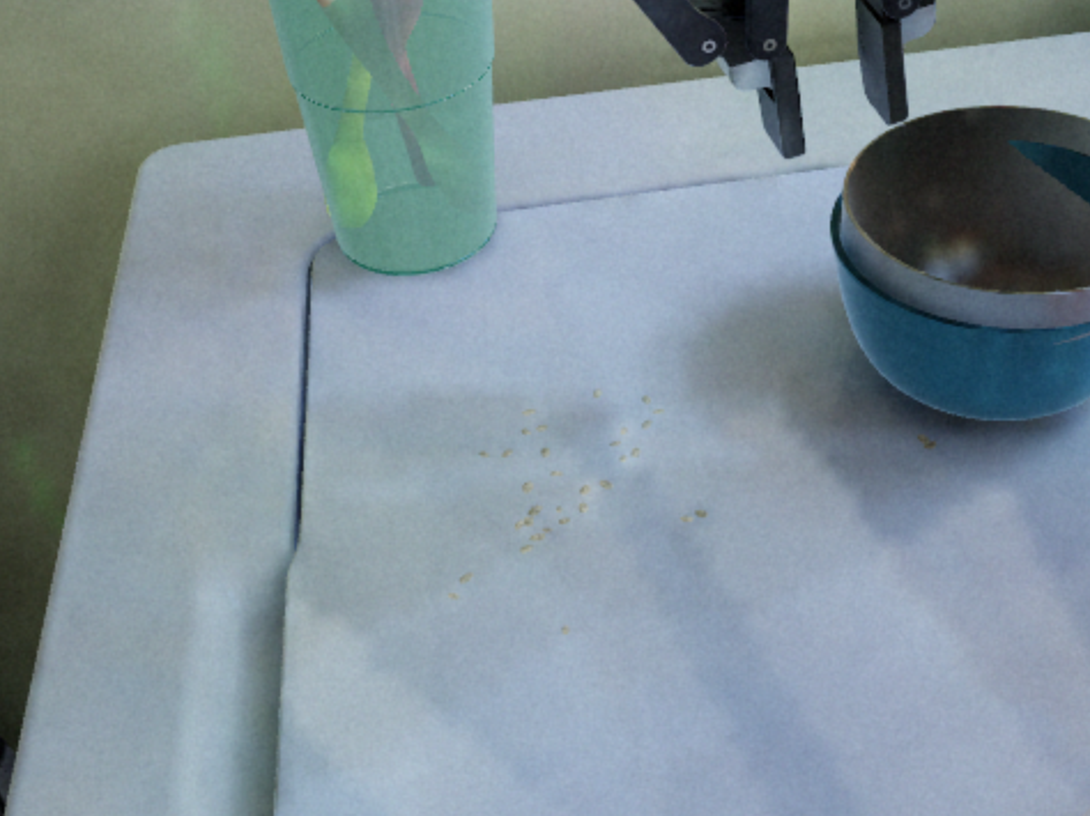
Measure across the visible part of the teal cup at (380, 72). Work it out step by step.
Real span: about 7.5 cm
Edges: (290, 78), (492, 66)
Apparent span = sqrt((492 - 290)^2 + (78 - 66)^2) = 202 px
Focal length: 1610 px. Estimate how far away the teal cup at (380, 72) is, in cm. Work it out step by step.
Distance from the camera = focal length * real span / apparent span = 1610 * 7.5 / 202 = 59.8 cm
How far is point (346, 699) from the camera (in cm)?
47.6
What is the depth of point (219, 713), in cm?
48.6
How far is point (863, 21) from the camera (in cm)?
49.4
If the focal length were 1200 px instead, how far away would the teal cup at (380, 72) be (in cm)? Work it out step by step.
Distance from the camera = focal length * real span / apparent span = 1200 * 7.5 / 202 = 44.6 cm
